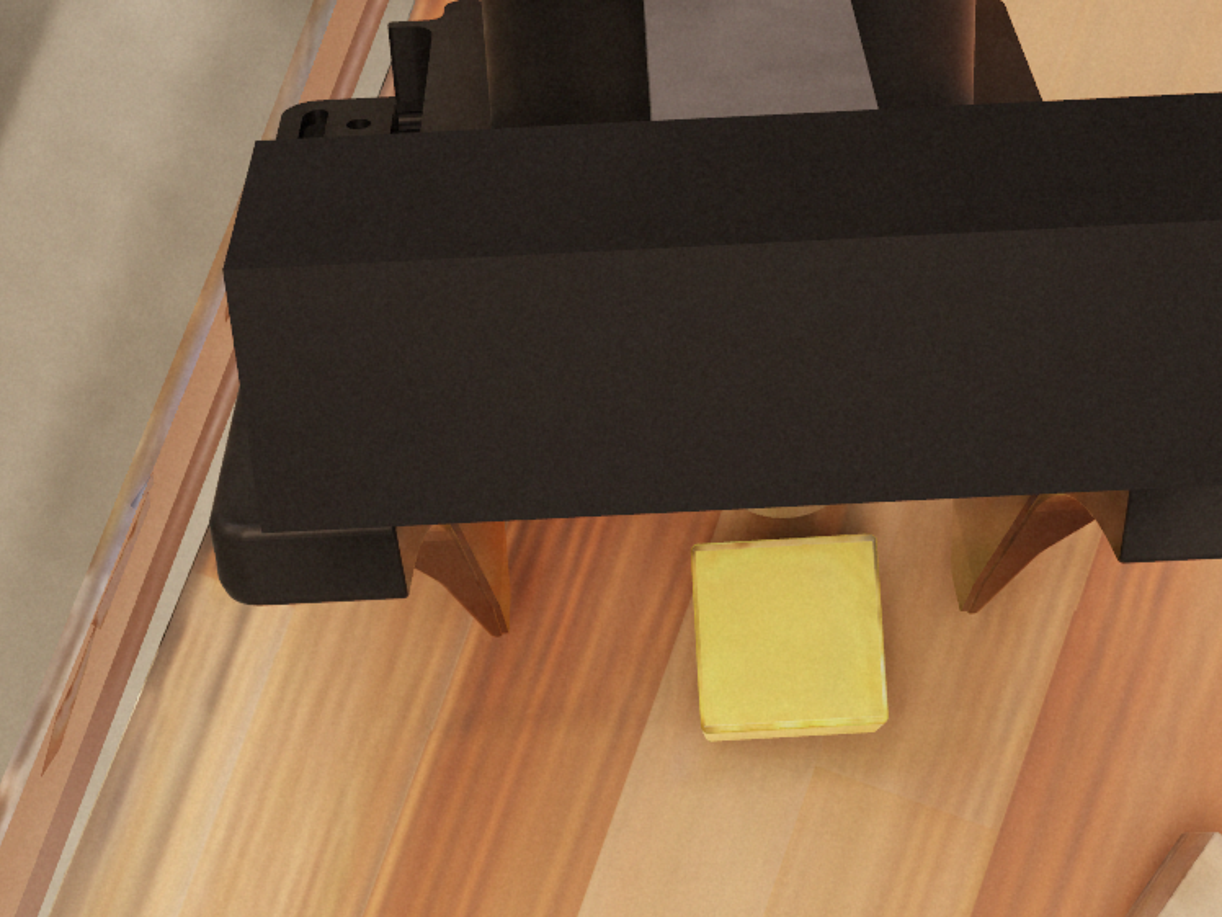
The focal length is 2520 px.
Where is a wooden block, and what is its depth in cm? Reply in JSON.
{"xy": [1188, 914], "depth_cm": 37.5}
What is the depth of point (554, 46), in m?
0.27
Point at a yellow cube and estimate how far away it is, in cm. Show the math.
Location: (814, 679)
Edges: (783, 539), (795, 737)
Size in pixels = sqrt((795 - 783)^2 + (737 - 539)^2) = 198 px
Real size: about 3.1 cm
Distance = focal length * real size / size in pixels = 2520 * 3.1 / 198 = 39.5 cm
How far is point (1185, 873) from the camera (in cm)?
37.7
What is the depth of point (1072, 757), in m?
0.41
